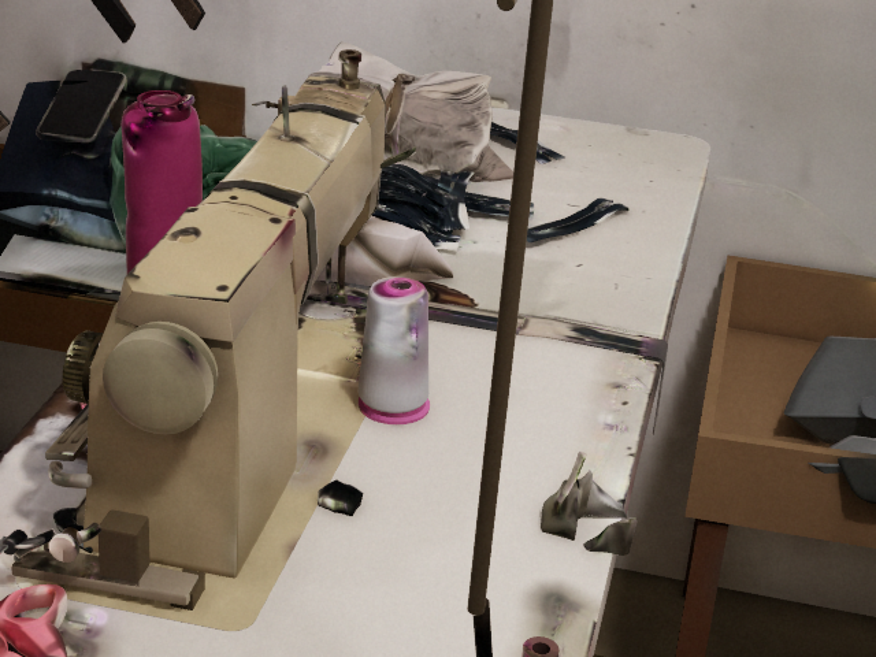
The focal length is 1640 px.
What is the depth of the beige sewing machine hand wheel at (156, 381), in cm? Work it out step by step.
Real size ≈ 7.7 cm
Edges: (129, 422), (192, 331)
Apparent size = sqrt((192 - 129)^2 + (422 - 331)^2) = 111 px
Depth = focal length * real size / apparent size = 1640 * 7.7 / 111 = 113.8 cm
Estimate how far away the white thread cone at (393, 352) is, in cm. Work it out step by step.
Real size ≈ 12.6 cm
Edges: (393, 276), (393, 423)
Apparent size = 423 - 276 = 147 px
Depth = focal length * real size / apparent size = 1640 * 12.6 / 147 = 140.6 cm
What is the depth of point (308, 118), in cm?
139.3
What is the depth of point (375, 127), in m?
1.45
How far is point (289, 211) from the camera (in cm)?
124.4
